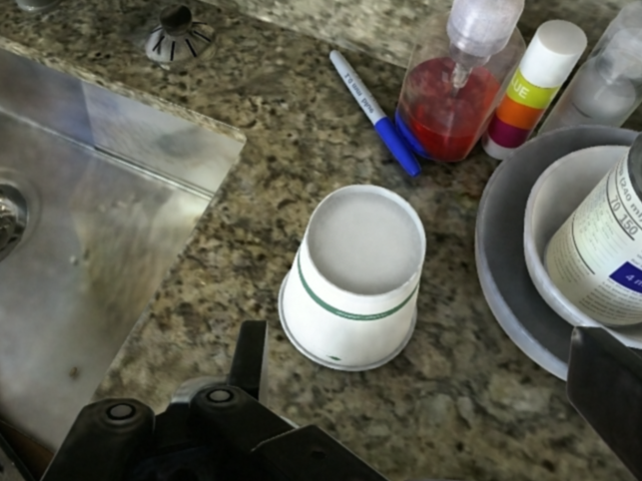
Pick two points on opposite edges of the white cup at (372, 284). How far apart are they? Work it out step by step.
True size ≈ 7.3 cm
Opposite edges: (297, 252), (416, 303)
Size in the image = √((416 - 297)² + (303 - 252)²) = 129 px
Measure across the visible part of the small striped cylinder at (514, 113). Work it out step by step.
True size ≈ 2.8 cm
Opposite edges: (498, 105), (536, 125)
Size in the image = √((536 - 498)² + (125 - 105)²) = 43 px
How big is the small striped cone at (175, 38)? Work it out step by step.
True size ≈ 5.9 cm
Opposite edges: (154, 26), (210, 58)
Size in the image = √((210 - 154)² + (58 - 26)²) = 64 px
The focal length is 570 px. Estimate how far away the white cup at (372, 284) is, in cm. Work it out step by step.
Distance from the camera = focal length × true size / size in the image = 570 × 7.3 / 129 = 32.3 cm
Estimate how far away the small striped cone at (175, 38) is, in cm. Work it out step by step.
Distance from the camera = focal length × true size / size in the image = 570 × 5.9 / 64 = 52.5 cm
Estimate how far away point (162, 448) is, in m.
0.102
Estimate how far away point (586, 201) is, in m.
0.323
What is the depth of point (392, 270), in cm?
28.5
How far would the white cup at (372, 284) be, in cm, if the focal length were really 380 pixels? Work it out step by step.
Distance from the camera = focal length × true size / size in the image = 380 × 7.3 / 129 = 21.5 cm
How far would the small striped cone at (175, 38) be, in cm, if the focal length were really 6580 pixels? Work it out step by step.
Distance from the camera = focal length × true size / size in the image = 6580 × 5.9 / 64 = 606.6 cm
